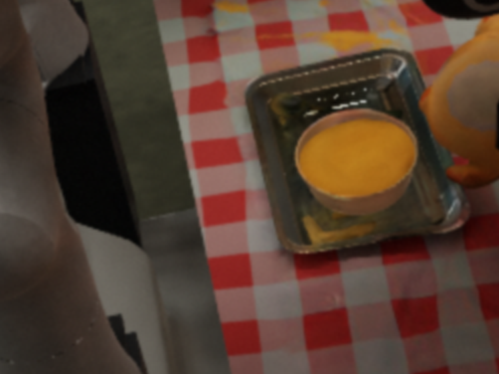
Looking at the yellow bowl filling seen at (381, 177), how wide is it?
0.11 m
Could you estimate how far the beige bowl seen at (361, 202) is from the camera?
1.41 m
Not the pixel distance, the real one: how far is the yellow bowl filling seen at (381, 177) from the beige bowl seen at (361, 202)?
0.03 m
Looking at this photo, what's the depth of the yellow bowl filling seen at (381, 177)?
1.42 m
